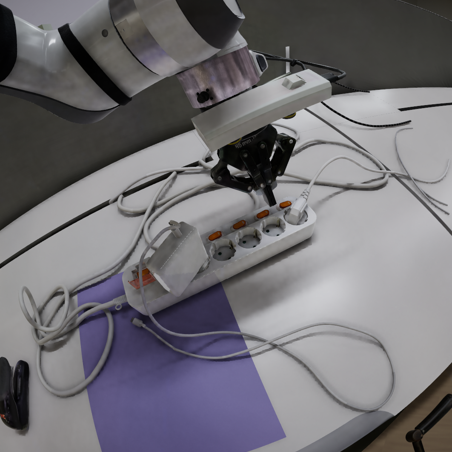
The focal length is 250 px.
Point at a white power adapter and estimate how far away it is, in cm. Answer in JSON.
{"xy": [171, 260], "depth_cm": 27.9}
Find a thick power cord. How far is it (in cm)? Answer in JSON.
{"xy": [167, 200], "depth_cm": 49.1}
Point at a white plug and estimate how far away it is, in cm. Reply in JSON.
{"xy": [299, 204], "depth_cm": 37.7}
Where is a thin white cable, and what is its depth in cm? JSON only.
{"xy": [135, 321], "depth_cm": 35.2}
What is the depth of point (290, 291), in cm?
36.7
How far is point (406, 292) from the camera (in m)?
0.341
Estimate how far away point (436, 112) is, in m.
0.681
